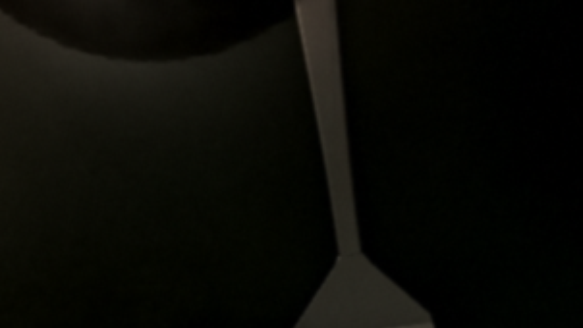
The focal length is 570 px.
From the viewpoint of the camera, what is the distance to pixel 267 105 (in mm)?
204

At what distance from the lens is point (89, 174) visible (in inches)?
8.13

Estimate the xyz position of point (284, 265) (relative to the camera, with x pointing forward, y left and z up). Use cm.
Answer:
(20.8, 0.3, -3.8)

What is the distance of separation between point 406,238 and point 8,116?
0.150 metres

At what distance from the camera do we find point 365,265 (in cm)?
20.5

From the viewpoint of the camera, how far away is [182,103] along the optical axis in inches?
8.04

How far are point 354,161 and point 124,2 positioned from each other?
9.6 centimetres

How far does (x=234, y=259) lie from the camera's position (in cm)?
20.8

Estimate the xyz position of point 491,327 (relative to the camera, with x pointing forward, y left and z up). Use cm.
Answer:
(20.9, -7.5, -6.2)

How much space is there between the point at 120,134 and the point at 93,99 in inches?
0.59

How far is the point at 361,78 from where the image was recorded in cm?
20.3

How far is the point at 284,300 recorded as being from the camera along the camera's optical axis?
0.209 meters

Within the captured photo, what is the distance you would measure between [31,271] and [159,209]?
55 mm

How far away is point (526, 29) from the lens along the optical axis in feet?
0.659
